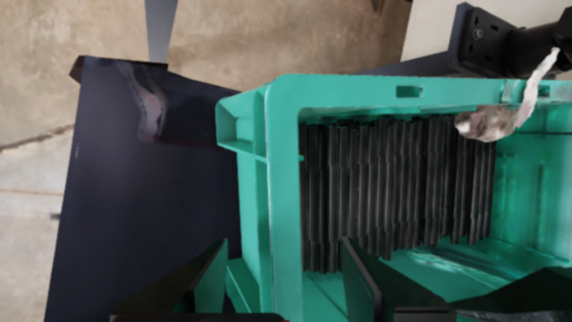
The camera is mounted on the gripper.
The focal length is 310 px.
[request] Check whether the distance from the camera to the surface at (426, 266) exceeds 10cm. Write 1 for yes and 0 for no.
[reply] 1
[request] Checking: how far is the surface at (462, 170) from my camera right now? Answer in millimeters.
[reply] 337mm
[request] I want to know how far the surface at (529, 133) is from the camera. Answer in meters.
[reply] 0.312m
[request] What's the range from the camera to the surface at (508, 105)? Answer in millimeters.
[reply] 249mm
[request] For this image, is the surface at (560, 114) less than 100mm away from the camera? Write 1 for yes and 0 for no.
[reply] 0
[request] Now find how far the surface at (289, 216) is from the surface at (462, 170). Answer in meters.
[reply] 0.253m
